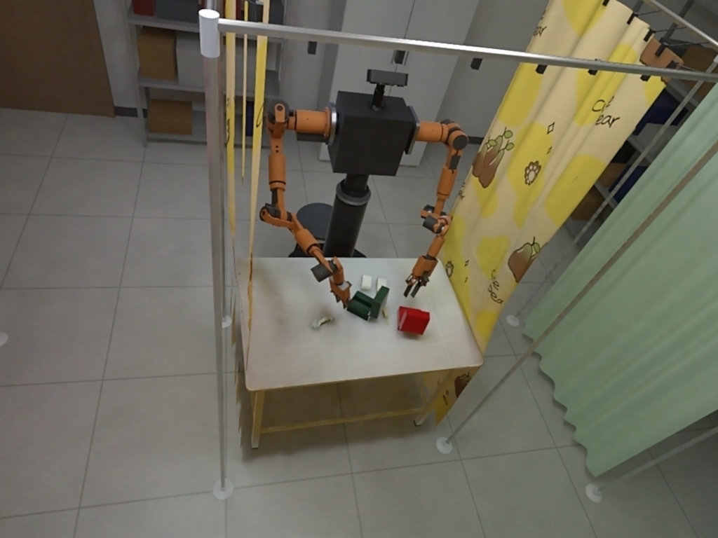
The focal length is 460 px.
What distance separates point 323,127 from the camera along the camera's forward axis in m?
1.799

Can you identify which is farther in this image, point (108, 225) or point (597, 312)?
point (108, 225)

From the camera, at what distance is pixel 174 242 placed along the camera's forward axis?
9.922ft

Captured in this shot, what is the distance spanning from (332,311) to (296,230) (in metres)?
0.425

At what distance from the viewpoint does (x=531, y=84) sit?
1.639 metres

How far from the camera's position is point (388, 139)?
1.837 m

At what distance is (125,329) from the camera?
2550mm

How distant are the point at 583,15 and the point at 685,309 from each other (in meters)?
1.334

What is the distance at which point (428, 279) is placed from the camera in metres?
1.924

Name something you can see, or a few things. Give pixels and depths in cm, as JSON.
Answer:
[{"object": "red watch box", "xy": [420, 318], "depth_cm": 189.0}, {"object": "green watch box", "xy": [360, 300], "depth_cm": 204.5}]

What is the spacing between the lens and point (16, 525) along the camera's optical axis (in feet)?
6.182

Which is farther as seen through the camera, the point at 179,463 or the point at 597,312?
the point at 597,312

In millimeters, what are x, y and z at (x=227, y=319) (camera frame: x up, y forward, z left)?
(-298, 2711, 771)

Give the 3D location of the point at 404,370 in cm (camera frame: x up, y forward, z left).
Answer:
(-41.4, 187.9, -18.4)

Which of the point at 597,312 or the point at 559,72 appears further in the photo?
the point at 597,312

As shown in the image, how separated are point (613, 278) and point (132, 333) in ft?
8.453

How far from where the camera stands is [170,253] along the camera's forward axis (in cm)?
296.1

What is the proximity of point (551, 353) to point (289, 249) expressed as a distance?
5.923ft
